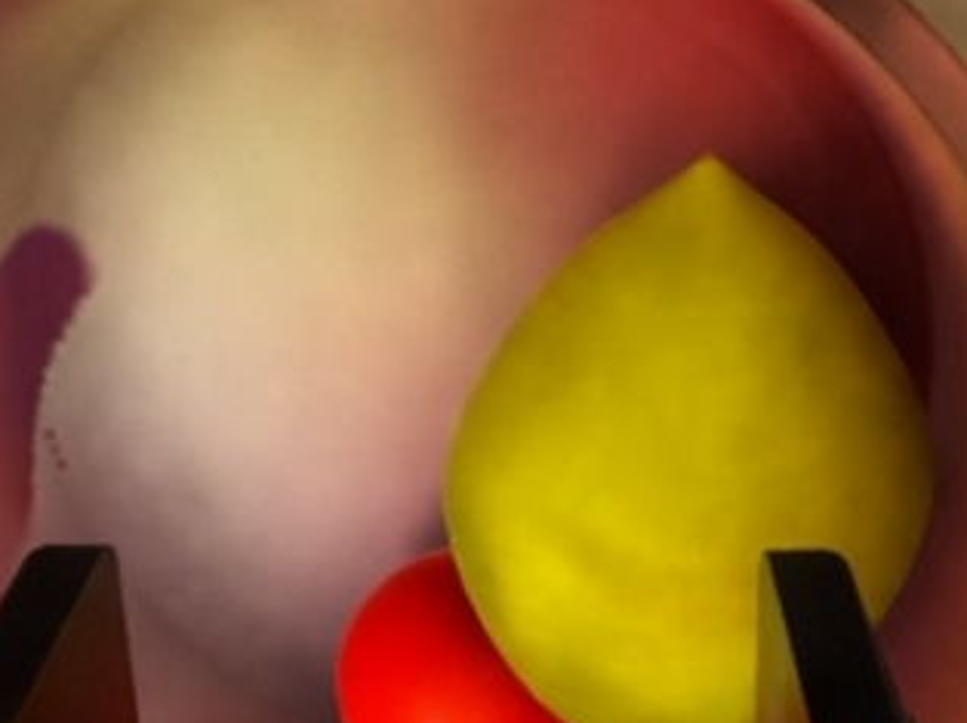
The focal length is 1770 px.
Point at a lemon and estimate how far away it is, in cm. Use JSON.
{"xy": [728, 355], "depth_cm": 14.7}
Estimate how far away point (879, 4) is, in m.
0.123
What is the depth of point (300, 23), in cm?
17.7
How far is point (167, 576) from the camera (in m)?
0.206
